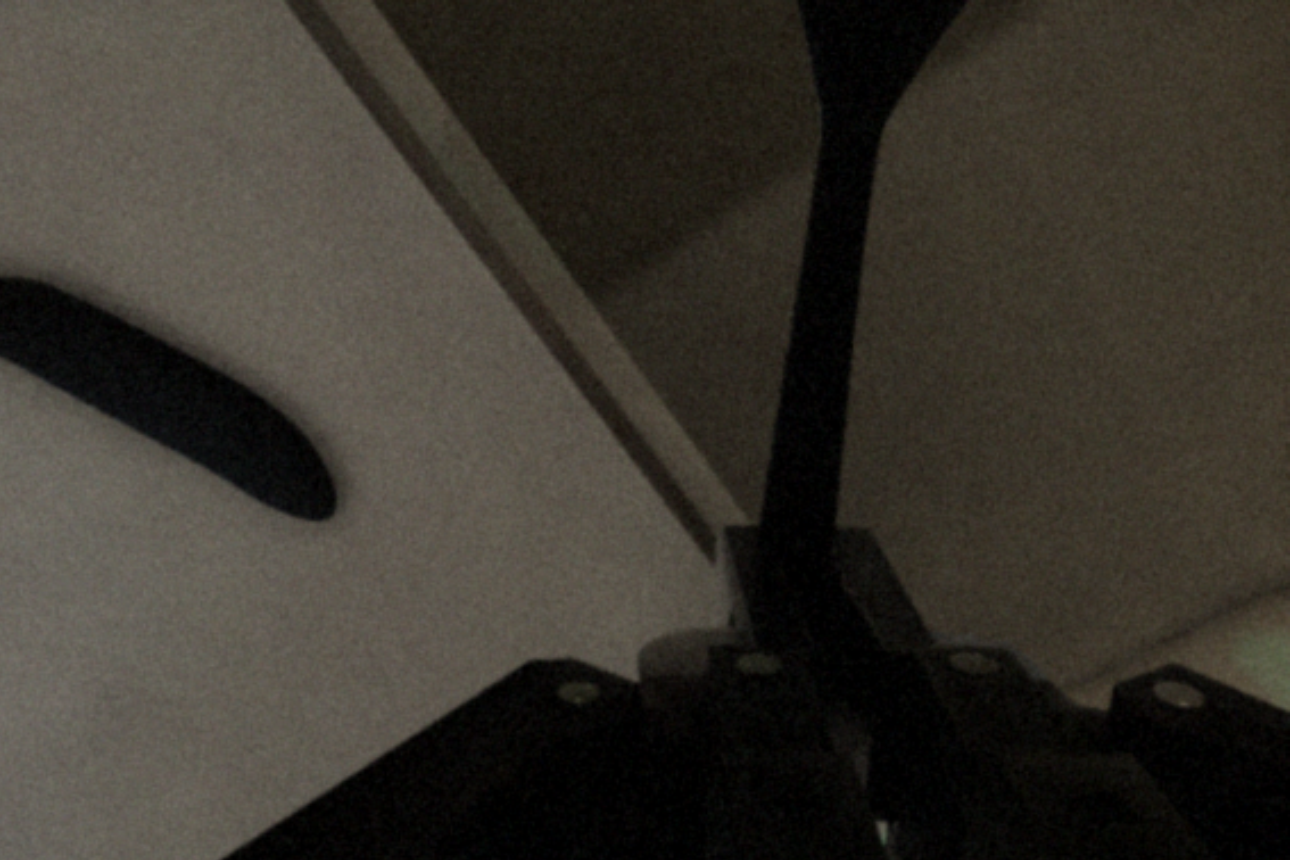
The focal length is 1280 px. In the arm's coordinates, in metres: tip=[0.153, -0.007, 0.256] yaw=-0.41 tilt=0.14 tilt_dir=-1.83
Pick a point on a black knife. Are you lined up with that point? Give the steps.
Black knife: pixel (178, 392)
Spot straight below the gripper: (660, 184)
Gap right in the image: about -0.089 m
Gap up in the image: about 0.012 m, after correcting for the viewing angle (in raw pixels, the point is below the landing spot)
Image right, in the arm's axes = (cos(yaw), sin(yaw)) = (cos(-0.41), sin(-0.41)) = (0.917, -0.399)
Image up, in the arm's axes = (-sin(yaw), cos(yaw)) = (0.399, 0.917)
Move = gap right * image right + gap up * image up = -0.089 * (0.917, -0.399) + 0.012 * (0.399, 0.917) = (-0.077, 0.047) m
Target = tip + move = (0.153, -0.007) + (-0.077, 0.047) = (0.076, 0.040) m
Length of the move = sqrt((-0.077)^2 + 0.047^2) = 0.090 m
Lined up (within 0.02 m)? 0.090 >= 0.02, so no
